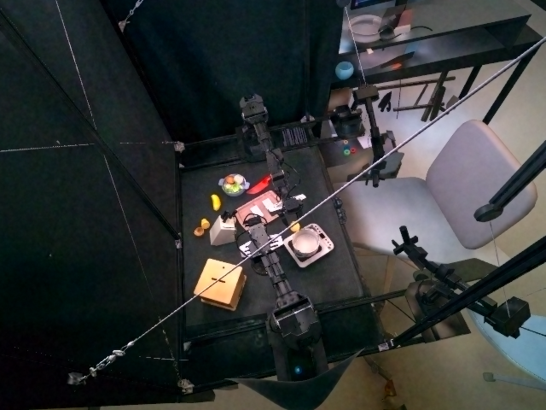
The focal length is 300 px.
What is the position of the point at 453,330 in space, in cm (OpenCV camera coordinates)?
(62.2, 43.1, 104.6)

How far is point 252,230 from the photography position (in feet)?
3.055

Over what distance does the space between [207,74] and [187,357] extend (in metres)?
1.222

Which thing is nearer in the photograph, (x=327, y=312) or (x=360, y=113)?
(x=327, y=312)

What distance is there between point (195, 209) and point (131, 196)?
48.9 cm

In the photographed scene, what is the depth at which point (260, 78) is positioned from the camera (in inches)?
59.70

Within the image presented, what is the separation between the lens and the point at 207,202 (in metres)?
1.514

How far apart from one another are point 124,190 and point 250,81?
2.934ft

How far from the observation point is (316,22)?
132.2 centimetres

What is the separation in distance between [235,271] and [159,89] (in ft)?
3.009

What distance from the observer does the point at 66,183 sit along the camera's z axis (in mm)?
692

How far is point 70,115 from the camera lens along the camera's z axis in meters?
0.765

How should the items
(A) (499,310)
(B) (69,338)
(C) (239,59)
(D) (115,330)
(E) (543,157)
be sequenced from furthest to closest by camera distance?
(C) (239,59)
(A) (499,310)
(D) (115,330)
(B) (69,338)
(E) (543,157)

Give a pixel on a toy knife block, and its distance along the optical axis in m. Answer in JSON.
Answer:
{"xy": [220, 237], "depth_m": 1.318}

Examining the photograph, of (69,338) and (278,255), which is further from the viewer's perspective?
(278,255)

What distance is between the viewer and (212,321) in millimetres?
1202

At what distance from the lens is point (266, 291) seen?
1246 mm

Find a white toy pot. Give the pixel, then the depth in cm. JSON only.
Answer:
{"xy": [310, 240], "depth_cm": 130.9}

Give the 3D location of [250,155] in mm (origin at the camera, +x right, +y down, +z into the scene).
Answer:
(-120, -260, 1610)
